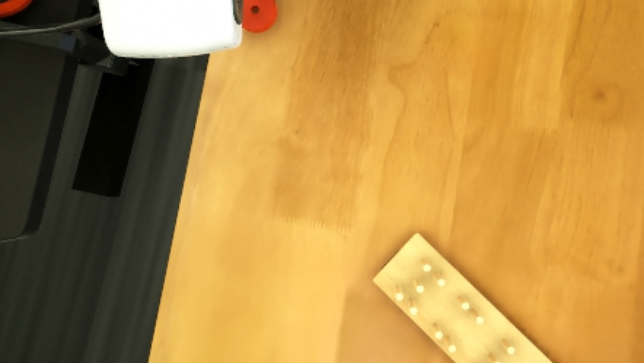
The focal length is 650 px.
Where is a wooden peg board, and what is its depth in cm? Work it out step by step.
Location: (503, 350)
Edge pixels: (447, 354), (493, 306)
Apparent span = sqrt((493 - 447)^2 + (354 - 306)^2) = 66 px
True span ≈ 5.1 cm
Distance from the camera = focal length * true span / apparent span = 650 * 5.1 / 66 = 50.2 cm
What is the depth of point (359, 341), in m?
0.521
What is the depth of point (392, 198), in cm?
53.7
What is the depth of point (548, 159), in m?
0.539
